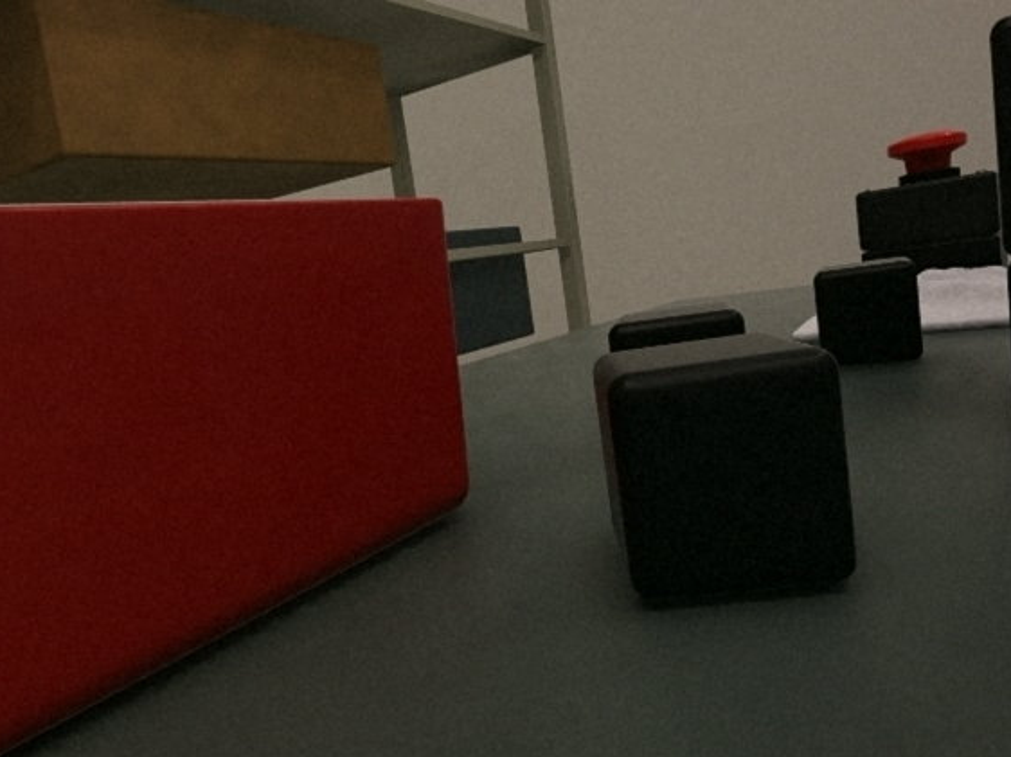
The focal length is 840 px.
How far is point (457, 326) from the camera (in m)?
1.484
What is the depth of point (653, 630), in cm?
10.2
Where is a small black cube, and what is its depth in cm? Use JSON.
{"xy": [738, 516], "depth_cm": 10.3}
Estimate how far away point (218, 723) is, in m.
0.096
